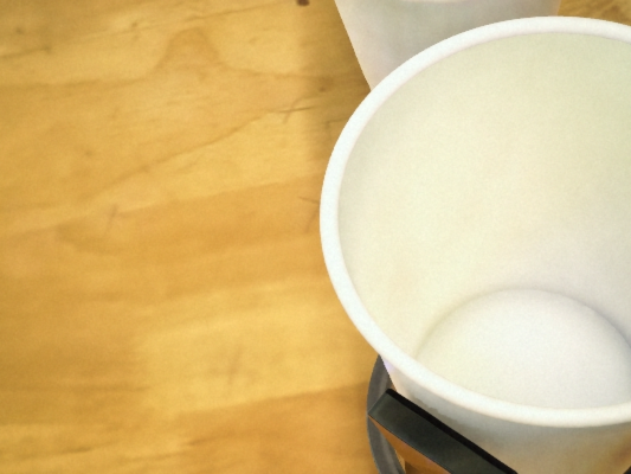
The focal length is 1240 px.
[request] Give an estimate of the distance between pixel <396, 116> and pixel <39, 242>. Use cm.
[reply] 21.2 centimeters.
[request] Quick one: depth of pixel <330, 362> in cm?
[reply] 40.0 centimeters.
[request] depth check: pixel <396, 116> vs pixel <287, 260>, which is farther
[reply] Pixel <287, 260>.
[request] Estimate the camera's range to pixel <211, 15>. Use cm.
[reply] 46.2 centimeters.
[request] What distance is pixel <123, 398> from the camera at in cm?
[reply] 40.4 centimeters.
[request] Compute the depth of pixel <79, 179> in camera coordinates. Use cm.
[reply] 44.1 centimeters.
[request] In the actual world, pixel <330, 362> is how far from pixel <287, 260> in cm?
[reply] 3.9 centimeters.
